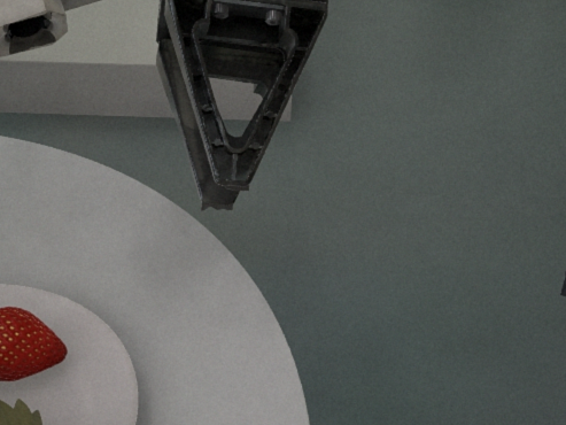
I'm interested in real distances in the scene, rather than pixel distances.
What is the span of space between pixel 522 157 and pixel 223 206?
4.864 ft

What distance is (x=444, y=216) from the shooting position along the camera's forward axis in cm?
160.9

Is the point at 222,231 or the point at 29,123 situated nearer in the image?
the point at 222,231

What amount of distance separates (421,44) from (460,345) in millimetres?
1005

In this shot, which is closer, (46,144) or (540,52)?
(46,144)

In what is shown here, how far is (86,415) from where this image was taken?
0.361m

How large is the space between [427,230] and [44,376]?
49.04 inches

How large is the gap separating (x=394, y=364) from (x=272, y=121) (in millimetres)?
1019

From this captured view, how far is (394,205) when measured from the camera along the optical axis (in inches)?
64.31

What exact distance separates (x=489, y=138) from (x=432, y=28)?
1.665ft

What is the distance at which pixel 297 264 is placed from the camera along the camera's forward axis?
4.907 ft

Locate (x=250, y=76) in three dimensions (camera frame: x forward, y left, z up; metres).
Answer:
(0.391, 0.014, 0.060)

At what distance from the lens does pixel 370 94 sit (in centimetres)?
195.1

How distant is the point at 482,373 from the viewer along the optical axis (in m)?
1.309

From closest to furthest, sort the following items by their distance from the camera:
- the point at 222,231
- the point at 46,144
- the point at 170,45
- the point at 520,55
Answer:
the point at 170,45
the point at 222,231
the point at 46,144
the point at 520,55

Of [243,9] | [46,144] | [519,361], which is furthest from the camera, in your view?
[46,144]

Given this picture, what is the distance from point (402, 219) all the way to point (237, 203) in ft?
0.998

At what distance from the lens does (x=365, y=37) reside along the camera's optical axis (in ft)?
7.122

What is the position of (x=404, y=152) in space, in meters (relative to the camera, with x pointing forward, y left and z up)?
(1.773, -0.245, 0.121)

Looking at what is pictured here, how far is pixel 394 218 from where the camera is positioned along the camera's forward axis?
1601 mm

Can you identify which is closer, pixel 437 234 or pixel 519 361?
pixel 519 361

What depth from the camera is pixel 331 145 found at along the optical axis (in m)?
1.788

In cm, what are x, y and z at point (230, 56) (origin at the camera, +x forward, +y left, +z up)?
(39.2, 2.3, 6.9)
